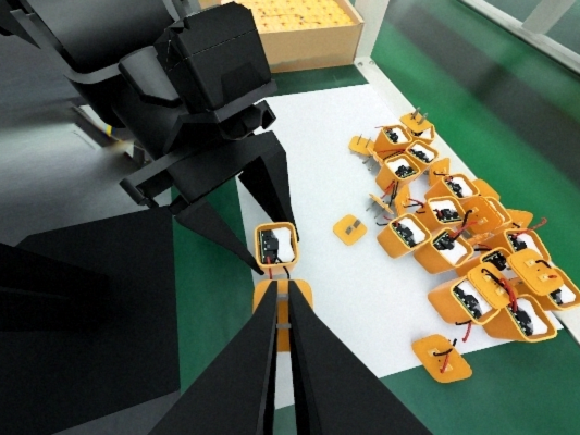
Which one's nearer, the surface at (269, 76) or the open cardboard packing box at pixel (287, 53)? The surface at (269, 76).
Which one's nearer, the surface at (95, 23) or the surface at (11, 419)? The surface at (95, 23).
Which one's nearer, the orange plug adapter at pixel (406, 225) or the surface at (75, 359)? The orange plug adapter at pixel (406, 225).
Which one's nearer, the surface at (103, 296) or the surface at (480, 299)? The surface at (480, 299).
